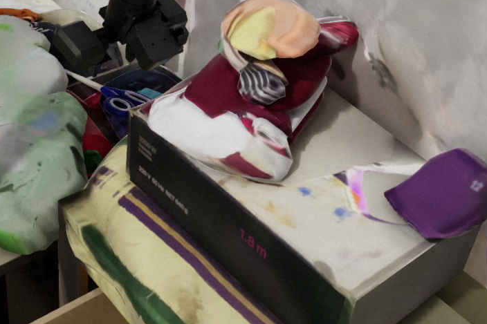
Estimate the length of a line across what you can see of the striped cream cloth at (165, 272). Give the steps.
Physical size ≈ 10.1 cm
Endpoints: (125, 306), (199, 245)
Apparent size = √((199 - 125)² + (306 - 245)²) = 96 px
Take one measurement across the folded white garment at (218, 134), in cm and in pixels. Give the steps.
Physical size ≈ 16.7 cm
Endpoints: (151, 105), (290, 166)
Apparent size = √((290 - 151)² + (166 - 105)²) = 152 px
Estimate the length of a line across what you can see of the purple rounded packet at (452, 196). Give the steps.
Physical size ≈ 8.4 cm
Endpoints: (426, 161), (475, 227)
Apparent size = √((475 - 426)² + (227 - 161)²) = 82 px
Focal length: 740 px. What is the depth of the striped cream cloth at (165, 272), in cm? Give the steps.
Distance from the camera = focal length × physical size / apparent size = 740 × 10.1 / 96 = 77.9 cm
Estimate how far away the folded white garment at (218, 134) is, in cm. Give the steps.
Distance from the camera = focal length × physical size / apparent size = 740 × 16.7 / 152 = 81.3 cm
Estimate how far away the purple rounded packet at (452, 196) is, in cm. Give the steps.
Distance from the camera = focal length × physical size / apparent size = 740 × 8.4 / 82 = 75.8 cm
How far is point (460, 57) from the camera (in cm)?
80.5
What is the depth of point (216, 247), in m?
0.799
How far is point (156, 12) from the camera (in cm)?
95.5
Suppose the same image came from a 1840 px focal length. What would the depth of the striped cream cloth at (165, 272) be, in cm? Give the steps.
Distance from the camera = focal length × physical size / apparent size = 1840 × 10.1 / 96 = 193.6 cm
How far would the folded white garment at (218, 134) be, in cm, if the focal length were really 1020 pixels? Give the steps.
Distance from the camera = focal length × physical size / apparent size = 1020 × 16.7 / 152 = 112.1 cm
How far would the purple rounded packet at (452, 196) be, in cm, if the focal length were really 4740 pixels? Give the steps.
Distance from the camera = focal length × physical size / apparent size = 4740 × 8.4 / 82 = 485.6 cm
